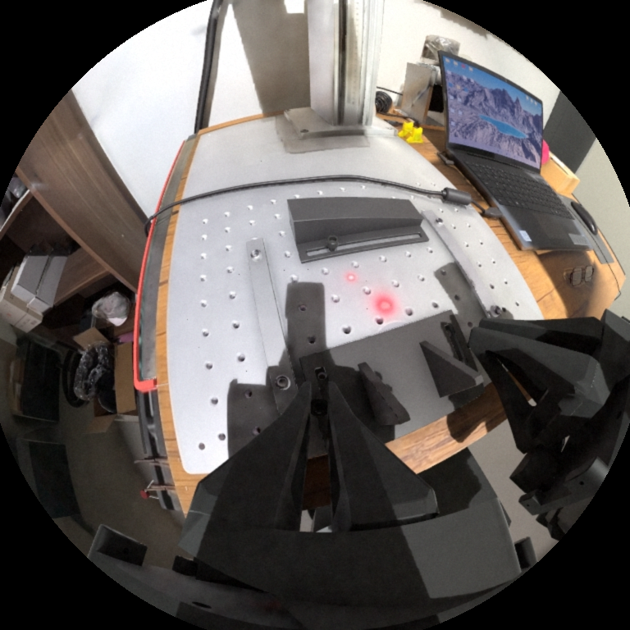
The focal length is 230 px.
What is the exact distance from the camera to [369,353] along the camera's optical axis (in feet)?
0.477

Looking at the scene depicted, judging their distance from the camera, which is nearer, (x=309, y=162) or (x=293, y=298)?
(x=293, y=298)

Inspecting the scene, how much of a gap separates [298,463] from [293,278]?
131 millimetres

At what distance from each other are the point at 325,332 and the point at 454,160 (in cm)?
37.0

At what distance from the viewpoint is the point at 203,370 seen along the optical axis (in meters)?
0.146

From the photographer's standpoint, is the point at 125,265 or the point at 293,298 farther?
the point at 125,265

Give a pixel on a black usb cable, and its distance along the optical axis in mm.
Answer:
(463, 195), 201 mm

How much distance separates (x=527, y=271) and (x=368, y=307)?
0.233 m

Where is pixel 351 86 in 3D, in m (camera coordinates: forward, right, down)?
(0.218, 0.055, -0.341)

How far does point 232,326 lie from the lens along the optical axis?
16.0 centimetres

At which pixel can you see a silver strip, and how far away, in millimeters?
(273, 332), 153 millimeters

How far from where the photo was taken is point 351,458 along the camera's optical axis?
0.163 ft

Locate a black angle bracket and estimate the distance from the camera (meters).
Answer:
(306,229), 0.170 meters

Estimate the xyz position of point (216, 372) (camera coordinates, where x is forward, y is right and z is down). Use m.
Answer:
(0.146, -0.068, 0.040)

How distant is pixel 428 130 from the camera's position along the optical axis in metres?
0.349

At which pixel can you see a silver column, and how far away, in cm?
(337, 61), 17.7 cm

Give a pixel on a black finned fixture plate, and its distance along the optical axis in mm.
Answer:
(420, 376), 138 mm

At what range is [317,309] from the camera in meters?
0.164

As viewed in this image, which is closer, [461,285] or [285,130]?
[461,285]

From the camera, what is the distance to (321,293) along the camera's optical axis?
0.169 meters

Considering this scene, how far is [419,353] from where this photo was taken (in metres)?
0.144

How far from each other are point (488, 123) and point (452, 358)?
47.3 centimetres

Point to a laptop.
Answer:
[491,148]
